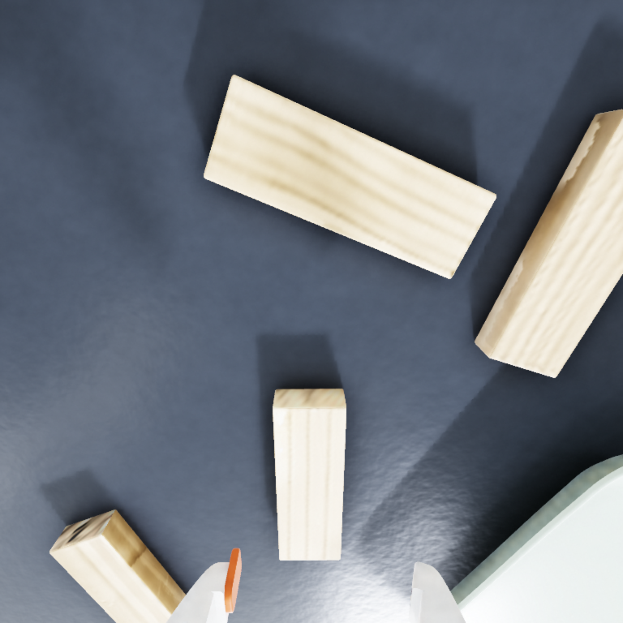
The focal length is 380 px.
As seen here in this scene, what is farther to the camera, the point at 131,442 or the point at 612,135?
the point at 131,442

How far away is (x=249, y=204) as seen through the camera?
9.7 centimetres

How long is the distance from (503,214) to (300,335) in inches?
2.52

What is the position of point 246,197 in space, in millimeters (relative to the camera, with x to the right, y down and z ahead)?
(-17, -29, 97)

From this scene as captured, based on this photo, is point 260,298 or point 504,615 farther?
point 504,615

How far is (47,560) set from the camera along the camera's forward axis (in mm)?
143

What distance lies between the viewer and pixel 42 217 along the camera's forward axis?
9.8cm

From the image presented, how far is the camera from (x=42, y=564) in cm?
14.4

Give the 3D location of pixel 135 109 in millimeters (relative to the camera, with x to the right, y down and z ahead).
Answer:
(-42, -48, 89)

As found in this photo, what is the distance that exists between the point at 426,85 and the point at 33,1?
0.089m

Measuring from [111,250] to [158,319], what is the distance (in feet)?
0.073

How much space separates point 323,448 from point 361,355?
0.030 meters

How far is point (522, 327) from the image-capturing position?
0.327 ft

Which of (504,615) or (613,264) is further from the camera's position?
(504,615)

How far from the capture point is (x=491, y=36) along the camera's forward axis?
0.279ft

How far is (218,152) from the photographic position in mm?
83

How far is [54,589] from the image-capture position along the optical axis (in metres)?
0.149
